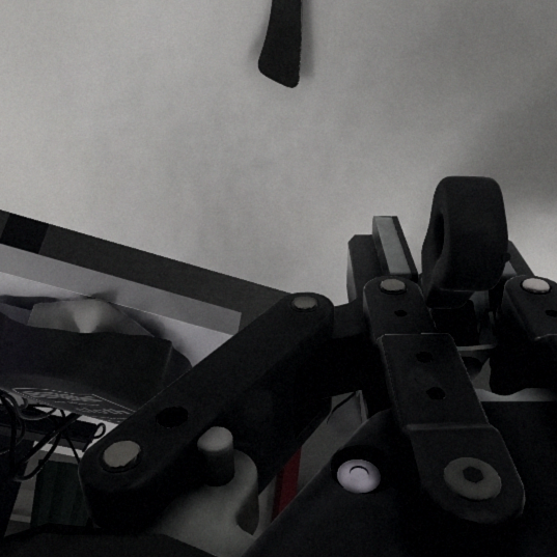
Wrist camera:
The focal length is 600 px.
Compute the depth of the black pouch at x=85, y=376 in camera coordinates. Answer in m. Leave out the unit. 0.460
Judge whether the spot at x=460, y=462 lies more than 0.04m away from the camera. Yes.
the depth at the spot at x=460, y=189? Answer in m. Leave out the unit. 0.094
